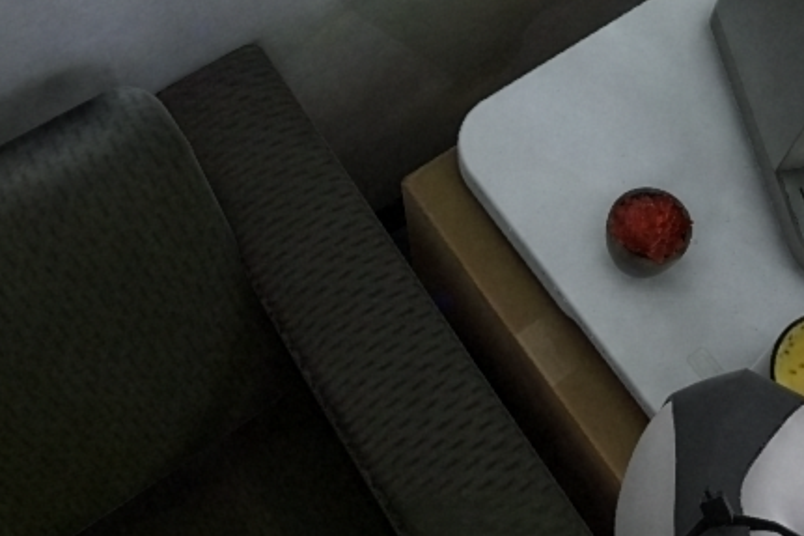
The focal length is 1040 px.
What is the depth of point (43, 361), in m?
0.759
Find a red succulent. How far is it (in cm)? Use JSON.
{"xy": [648, 213], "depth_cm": 74.7}
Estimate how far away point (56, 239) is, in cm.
73.4
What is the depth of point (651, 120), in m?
0.856
